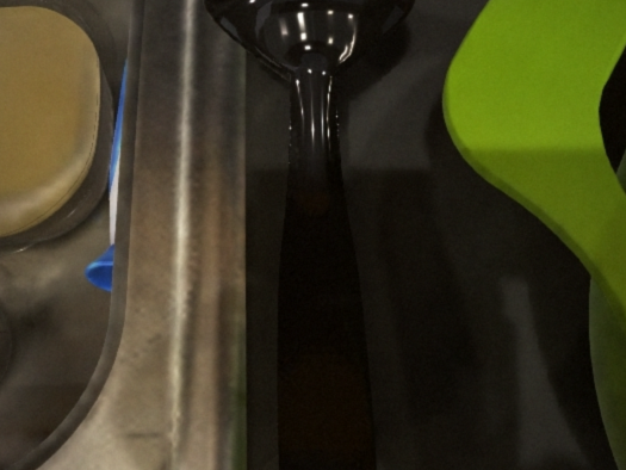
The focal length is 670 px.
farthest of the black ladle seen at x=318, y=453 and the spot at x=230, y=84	The spot at x=230, y=84
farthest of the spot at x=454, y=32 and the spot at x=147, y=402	The spot at x=454, y=32
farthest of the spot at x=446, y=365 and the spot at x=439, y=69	The spot at x=439, y=69
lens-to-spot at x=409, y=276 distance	21 cm
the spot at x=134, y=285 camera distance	21 cm
